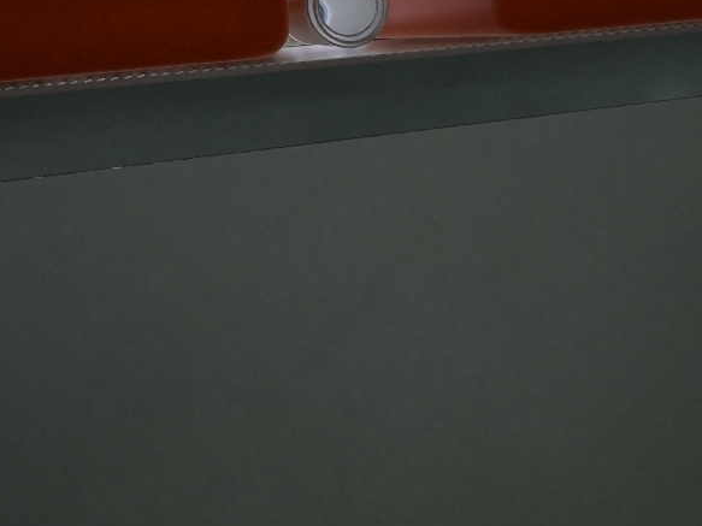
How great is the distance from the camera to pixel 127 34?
343 millimetres

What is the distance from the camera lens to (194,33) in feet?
1.148

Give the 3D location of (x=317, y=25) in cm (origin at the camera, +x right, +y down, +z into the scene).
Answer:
(-1.7, -12.4, 42.4)

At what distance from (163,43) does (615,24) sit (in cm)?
22.1

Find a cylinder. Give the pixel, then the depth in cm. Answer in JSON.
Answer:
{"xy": [342, 11], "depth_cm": 55.6}

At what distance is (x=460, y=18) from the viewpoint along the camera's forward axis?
1.483 ft

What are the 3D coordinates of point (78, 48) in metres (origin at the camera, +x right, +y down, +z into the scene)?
(-0.111, -0.088, 0.341)

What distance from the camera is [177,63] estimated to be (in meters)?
0.360

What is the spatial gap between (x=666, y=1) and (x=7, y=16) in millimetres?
302

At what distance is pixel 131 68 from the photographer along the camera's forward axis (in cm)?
35.6

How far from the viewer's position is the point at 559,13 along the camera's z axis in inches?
15.17

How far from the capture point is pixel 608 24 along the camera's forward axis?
0.399 meters

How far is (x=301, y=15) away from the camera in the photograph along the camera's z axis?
0.452 metres
